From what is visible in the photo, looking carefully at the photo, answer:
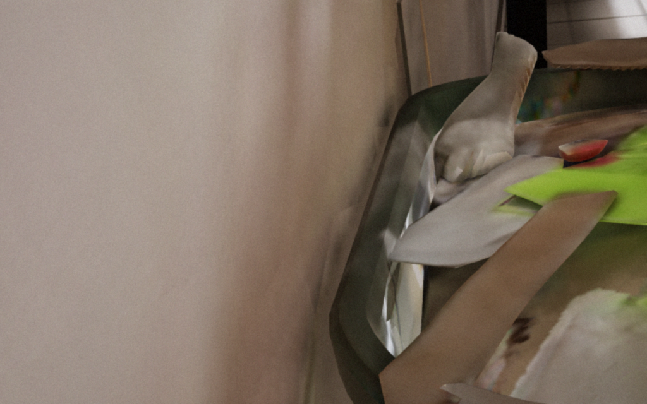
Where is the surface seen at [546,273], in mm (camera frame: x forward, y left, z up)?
(274, -84, -27)

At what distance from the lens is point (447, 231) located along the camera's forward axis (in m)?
0.350

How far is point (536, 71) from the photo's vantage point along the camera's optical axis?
1.649ft

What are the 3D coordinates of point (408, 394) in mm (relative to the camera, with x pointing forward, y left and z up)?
(230, -27, -61)

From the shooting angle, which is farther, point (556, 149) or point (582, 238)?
point (556, 149)

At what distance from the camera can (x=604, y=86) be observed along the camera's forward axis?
49.2cm

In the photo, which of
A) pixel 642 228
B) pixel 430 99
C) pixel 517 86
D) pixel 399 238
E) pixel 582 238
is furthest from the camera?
pixel 430 99

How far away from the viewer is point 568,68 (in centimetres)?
49.9

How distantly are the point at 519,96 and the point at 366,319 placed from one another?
0.743 ft

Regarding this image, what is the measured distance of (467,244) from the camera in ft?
1.084

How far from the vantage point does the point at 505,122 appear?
439mm

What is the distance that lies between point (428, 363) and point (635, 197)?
13.2 cm

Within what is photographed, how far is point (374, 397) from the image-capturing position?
26.3 cm

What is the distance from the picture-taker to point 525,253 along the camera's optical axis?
288mm

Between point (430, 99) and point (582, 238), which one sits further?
point (430, 99)

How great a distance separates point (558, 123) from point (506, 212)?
5.51 inches

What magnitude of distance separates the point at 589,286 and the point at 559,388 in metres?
0.053
